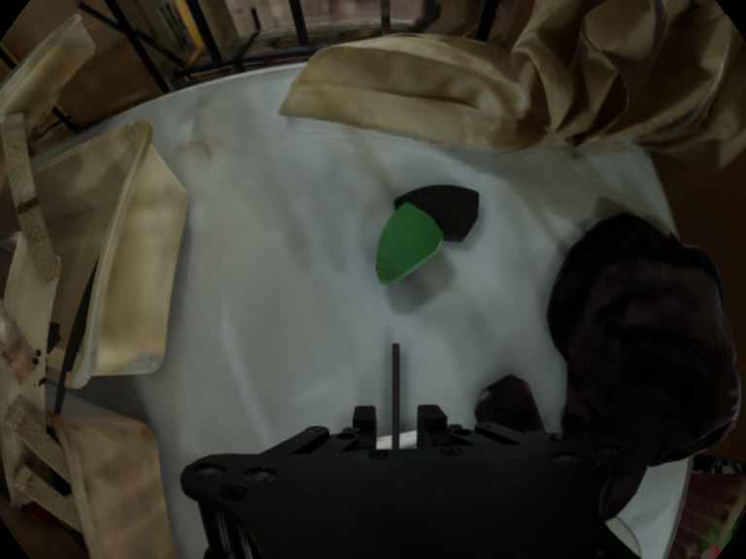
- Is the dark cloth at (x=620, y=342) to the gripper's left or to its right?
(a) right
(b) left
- (a) right
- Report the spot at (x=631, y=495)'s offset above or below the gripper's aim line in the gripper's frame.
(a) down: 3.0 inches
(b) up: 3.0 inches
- (a) down: 3.0 inches
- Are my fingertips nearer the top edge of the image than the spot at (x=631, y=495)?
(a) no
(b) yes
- (b) yes
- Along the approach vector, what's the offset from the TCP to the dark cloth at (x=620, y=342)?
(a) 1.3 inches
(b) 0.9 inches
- (a) 1.3 inches
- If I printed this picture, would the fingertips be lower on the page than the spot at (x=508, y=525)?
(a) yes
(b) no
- (b) no
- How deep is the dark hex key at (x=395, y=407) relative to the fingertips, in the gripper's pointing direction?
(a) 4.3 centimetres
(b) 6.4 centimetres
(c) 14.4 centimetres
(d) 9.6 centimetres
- (b) 6.4 centimetres
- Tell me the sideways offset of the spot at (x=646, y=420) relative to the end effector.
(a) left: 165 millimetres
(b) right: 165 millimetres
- (b) right: 165 millimetres
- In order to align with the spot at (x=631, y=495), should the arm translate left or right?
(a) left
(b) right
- (b) right
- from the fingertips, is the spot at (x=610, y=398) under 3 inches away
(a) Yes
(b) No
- (b) No
